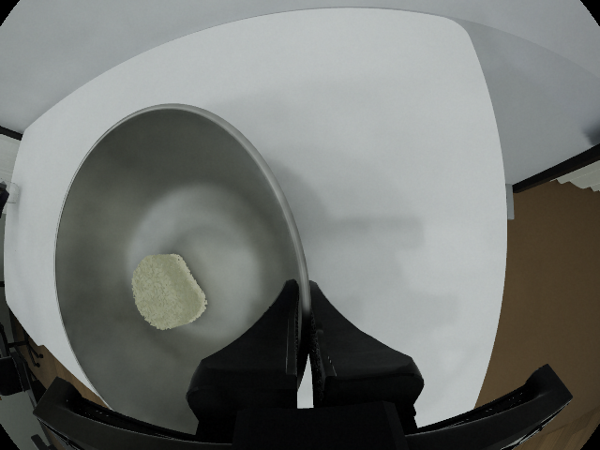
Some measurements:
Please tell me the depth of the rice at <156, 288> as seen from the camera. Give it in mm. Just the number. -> 172
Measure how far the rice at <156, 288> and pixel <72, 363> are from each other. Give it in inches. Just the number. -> 14.0
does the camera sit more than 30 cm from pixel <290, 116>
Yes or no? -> No
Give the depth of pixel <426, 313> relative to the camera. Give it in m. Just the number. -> 0.173
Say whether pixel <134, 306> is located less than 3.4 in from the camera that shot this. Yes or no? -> No
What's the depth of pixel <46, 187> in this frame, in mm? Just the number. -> 308
